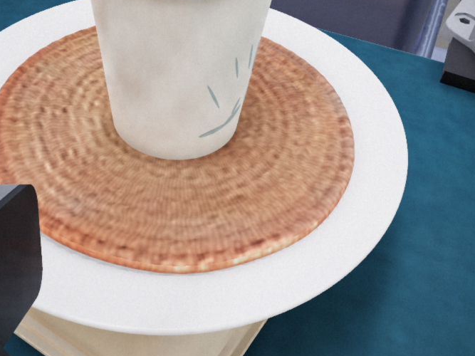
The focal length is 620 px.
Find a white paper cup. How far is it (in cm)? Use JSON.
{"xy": [163, 33], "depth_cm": 20.0}
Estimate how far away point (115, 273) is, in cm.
21.2
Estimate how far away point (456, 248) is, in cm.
32.4
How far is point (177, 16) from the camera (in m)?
0.195
